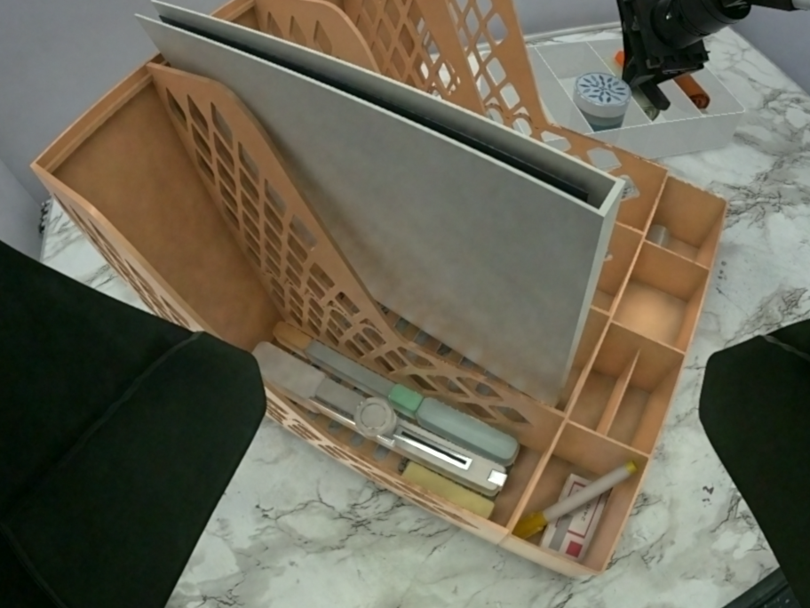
Input: Distance from the jaw tips to the spot at pixel (351, 239) along the approach axis? A rough figure will do.
Output: About 21 centimeters
Input: Along the gripper's pointing direction, how far is the fingertip plane from the spot at pixel (234, 255)? A rough figure will do.
Output: About 24 centimeters
Input: what sideways move puts the gripper in line with the spot at pixel (234, 255)? A rough figure will do.
Output: Left by 18 centimeters
Input: How far laterally do the gripper fingers have to travel to be aligned with the spot at pixel (351, 239)? A rough figure will do.
Output: Left by 8 centimeters
